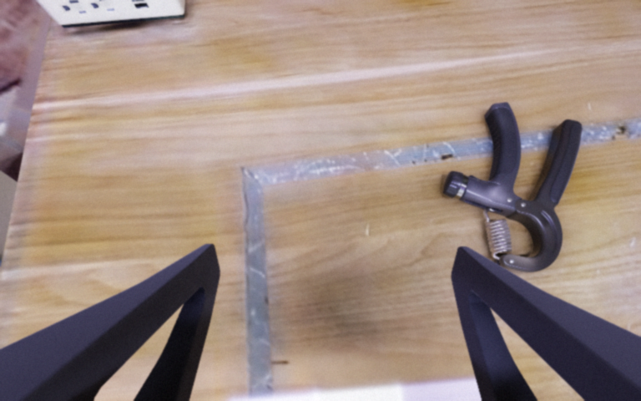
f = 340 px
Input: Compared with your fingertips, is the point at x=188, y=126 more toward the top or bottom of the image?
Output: Top.
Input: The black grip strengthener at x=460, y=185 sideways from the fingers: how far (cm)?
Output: Right by 11 cm.
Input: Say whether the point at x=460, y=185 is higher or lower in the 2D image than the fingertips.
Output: Higher.
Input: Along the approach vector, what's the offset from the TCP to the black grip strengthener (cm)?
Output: Approx. 16 cm.
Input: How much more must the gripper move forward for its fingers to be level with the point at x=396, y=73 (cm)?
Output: Approx. 28 cm.
